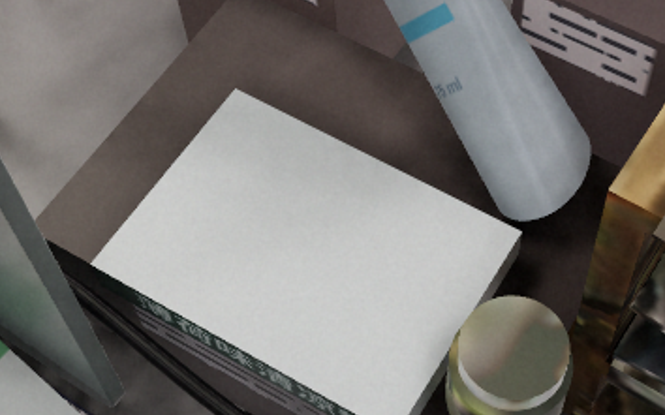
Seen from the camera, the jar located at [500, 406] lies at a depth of 305 mm.
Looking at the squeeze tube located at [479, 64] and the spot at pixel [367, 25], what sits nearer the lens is the squeeze tube located at [479, 64].
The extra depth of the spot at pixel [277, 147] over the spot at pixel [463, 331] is 55 mm.
